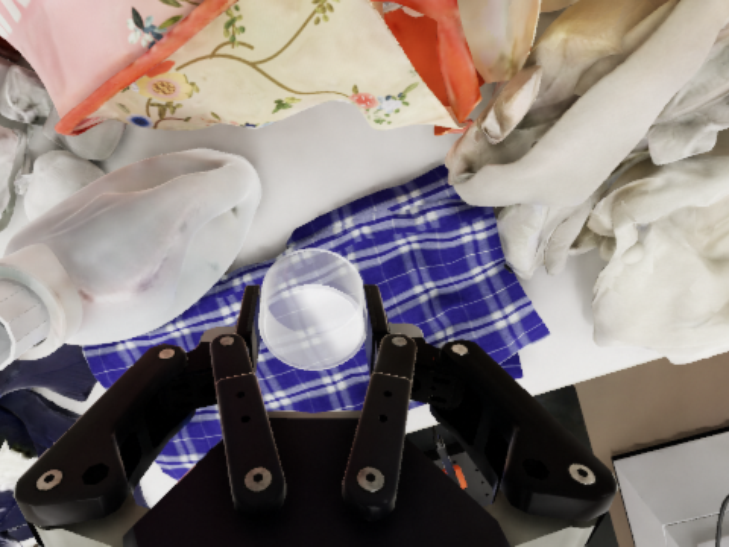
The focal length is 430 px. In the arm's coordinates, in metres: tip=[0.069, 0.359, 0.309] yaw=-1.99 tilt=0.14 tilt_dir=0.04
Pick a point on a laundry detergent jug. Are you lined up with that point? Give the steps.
Laundry detergent jug: pixel (111, 243)
Where the gripper would land: (328, 186)
Gap right in the image ≈ -0.120 m
Gap up in the image ≈ 0.007 m (measured parallel to the ground, though from here the point appears below the landing spot)
Image right, in the arm's axes = (cos(yaw), sin(yaw)) = (cos(-1.99), sin(-1.99)) = (-0.407, -0.913)
Image up, in the arm's axes = (-sin(yaw), cos(yaw)) = (0.913, -0.407)
Move = gap right × image right + gap up × image up = -0.120 × (-0.407, -0.913) + 0.007 × (0.913, -0.407) = (0.055, 0.107) m
New position = tip + move = (0.069, 0.359) + (0.055, 0.107) = (0.124, 0.466) m
Length of the move = √(0.055² + 0.107²) = 0.120 m
Lined up (within 0.02 m)? 0.120 ≥ 0.02, so no
